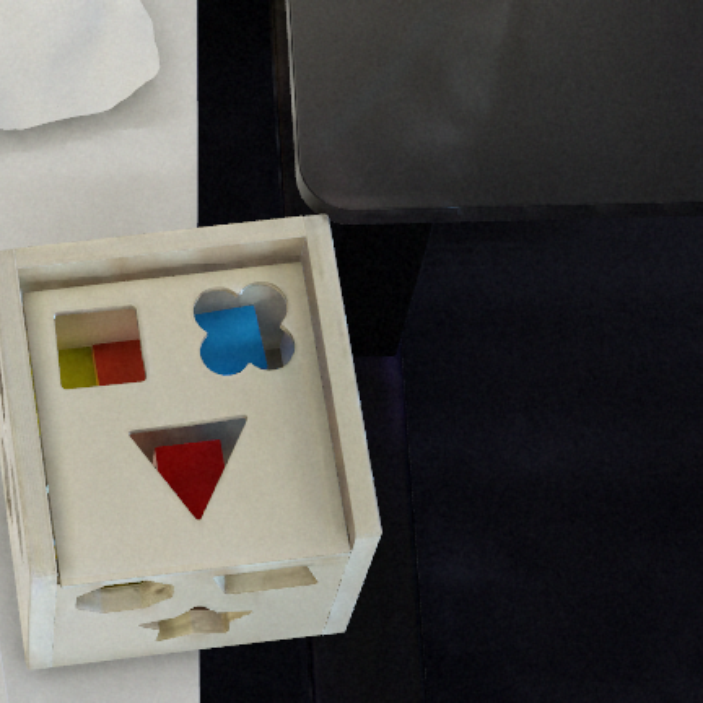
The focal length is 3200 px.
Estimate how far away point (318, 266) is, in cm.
130.9
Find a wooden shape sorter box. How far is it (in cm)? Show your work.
Pixel: (293, 560)
Edges: (0, 461), (362, 418)
Size in the image = √((362 - 0)² + (461 - 418)²) = 365 px
True size ≈ 15.2 cm
Depth = focal length · true size / size in the image = 3200 · 15.2 / 365 = 133.3 cm
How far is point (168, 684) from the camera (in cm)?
139.2
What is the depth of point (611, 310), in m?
2.269
